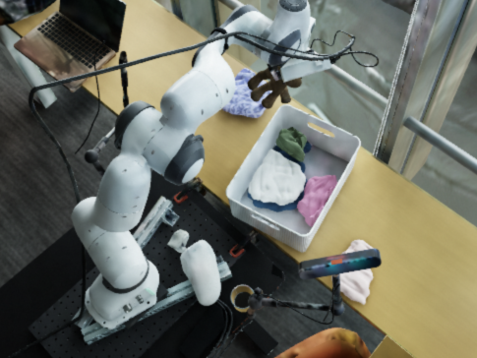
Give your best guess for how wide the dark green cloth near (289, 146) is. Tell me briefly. 0.10 m or so.
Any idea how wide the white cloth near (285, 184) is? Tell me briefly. It's about 0.16 m across.
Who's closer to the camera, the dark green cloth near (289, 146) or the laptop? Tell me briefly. The dark green cloth is nearer the lens.
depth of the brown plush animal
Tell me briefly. About 1.96 m.
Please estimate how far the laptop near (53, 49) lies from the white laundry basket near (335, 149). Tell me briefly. Roughly 1.13 m in a straight line.
